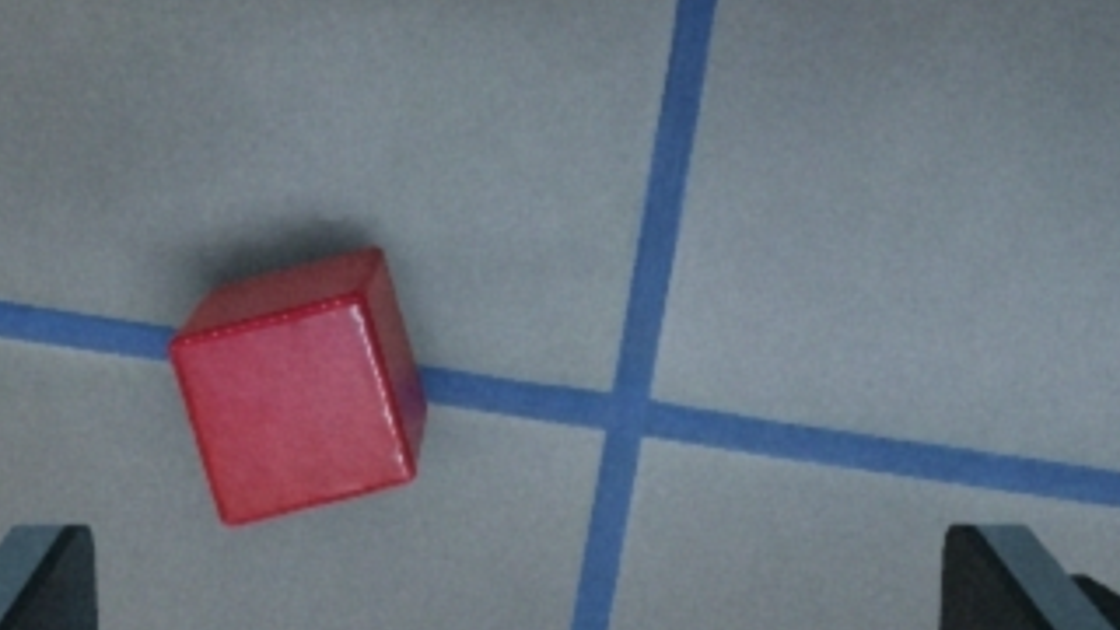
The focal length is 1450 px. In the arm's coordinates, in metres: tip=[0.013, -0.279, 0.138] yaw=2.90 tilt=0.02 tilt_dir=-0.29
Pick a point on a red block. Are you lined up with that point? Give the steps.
Red block: pixel (260, 348)
Going straight down, the gripper lands at: (518, 166)
Gap right in the image: about -0.061 m
Gap up in the image: about -0.034 m
Image right, in the arm's axes = (cos(yaw), sin(yaw)) = (cos(2.90), sin(2.90)) = (-0.971, 0.239)
Image up, in the arm's axes = (-sin(yaw), cos(yaw)) = (-0.239, -0.971)
Move = gap right * image right + gap up * image up = -0.061 * (-0.971, 0.239) + (-0.034) * (-0.239, -0.971) = (0.067, 0.018) m
Target = tip + move = (0.013, -0.279) + (0.067, 0.018) = (0.080, -0.261) m
Distance to move = sqrt(0.067^2 + 0.018^2) = 0.069 m
Lined up (within 0.02 m)? 0.069 >= 0.02, so no
